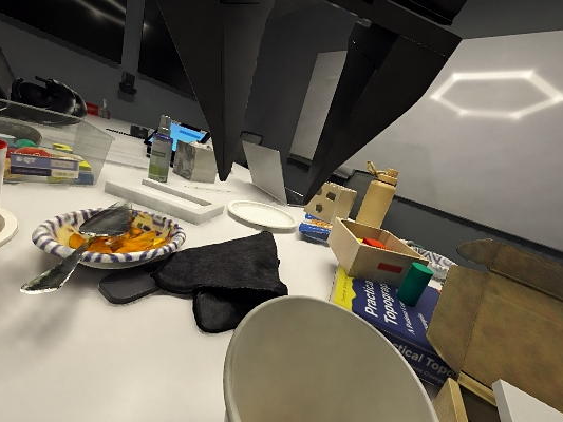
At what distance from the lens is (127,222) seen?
0.320 m

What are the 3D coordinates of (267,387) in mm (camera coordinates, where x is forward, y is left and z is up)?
(132, 7, -114)

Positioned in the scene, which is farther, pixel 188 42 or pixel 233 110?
pixel 233 110

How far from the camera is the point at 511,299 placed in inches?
7.55

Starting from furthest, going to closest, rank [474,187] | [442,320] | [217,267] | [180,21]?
[474,187], [217,267], [442,320], [180,21]

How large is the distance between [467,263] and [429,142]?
3.134 ft

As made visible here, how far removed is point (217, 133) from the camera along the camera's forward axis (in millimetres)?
92

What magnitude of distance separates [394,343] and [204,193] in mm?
634

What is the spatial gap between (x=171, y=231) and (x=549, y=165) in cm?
194.0

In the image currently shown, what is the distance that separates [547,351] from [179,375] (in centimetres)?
33.3

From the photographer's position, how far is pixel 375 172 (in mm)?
662

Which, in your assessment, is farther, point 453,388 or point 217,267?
point 217,267

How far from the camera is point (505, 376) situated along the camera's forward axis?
0.555ft

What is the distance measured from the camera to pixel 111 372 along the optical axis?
0.168m

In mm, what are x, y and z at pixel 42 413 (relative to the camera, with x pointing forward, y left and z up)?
(141, 147, -126)

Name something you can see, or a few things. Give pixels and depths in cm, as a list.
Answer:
- white plate (265, 215): 63.8 cm
- wooden box (393, 269): 31.8 cm
- serving spatula (49, 280): 18.1 cm
- tissue box (194, 166): 76.6 cm
- white rectangular tray (198, 205): 53.8 cm
- patterned bowl (167, 230): 34.7 cm

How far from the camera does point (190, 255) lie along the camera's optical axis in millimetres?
298

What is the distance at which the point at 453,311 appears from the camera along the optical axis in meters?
0.199
